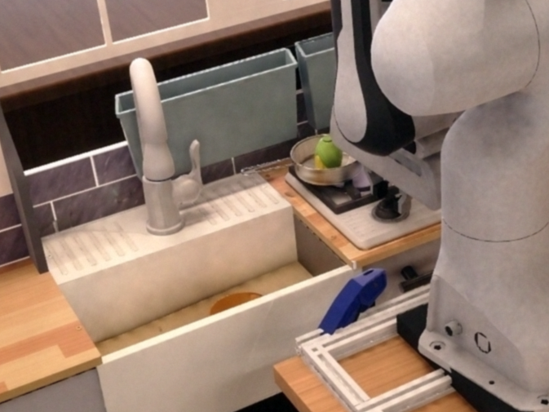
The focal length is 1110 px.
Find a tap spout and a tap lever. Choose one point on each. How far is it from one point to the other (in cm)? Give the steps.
Tap spout: at (150, 96), depth ≈ 123.9 cm
Tap lever: at (184, 181), depth ≈ 142.8 cm
Gap in the image plane ≈ 8.6 cm
Depth gap = 142.8 - 123.9 = 18.9 cm
Distance = √(gap in the image plane² + depth gap²) = √(8.6² + 18.9²) = 20.8 cm
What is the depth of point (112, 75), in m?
1.527
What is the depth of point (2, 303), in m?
1.327
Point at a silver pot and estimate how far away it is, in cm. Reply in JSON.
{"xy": [332, 177], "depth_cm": 144.0}
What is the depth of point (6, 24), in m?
1.680
